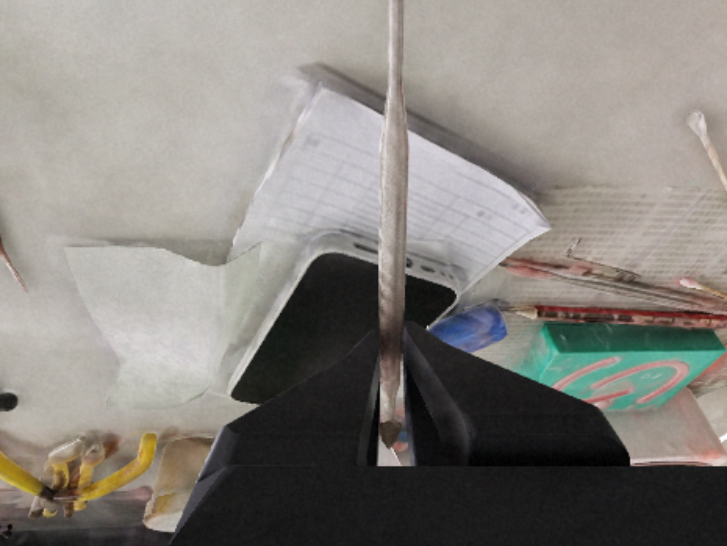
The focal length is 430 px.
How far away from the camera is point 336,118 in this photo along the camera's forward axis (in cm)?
13.5

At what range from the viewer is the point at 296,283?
0.588 ft

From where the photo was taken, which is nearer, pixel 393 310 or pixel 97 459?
pixel 393 310

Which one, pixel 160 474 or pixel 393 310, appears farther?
pixel 160 474

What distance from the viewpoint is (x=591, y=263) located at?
0.665 feet

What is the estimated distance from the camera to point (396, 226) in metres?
0.097

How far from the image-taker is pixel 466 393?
0.062m

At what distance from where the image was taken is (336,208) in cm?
16.4

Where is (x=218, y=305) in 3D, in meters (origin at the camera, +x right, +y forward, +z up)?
(-0.061, 0.186, -0.014)

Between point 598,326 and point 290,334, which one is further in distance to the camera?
point 598,326

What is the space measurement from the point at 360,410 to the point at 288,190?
10.8cm

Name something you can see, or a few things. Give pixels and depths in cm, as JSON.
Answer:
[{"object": "pencil", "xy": [618, 318], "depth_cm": 23.0}, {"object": "yellow curved rod", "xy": [14, 477], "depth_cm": 31.1}, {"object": "tissue sheet", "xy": [169, 355], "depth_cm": 22.3}]

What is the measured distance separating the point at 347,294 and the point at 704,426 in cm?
27.4

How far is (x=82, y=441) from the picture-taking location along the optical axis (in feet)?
0.983

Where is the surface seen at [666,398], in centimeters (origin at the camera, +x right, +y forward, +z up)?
(20.0, 27.9, -8.2)

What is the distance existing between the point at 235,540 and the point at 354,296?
0.144 m

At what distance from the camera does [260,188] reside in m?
0.158

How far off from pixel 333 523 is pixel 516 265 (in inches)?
6.84
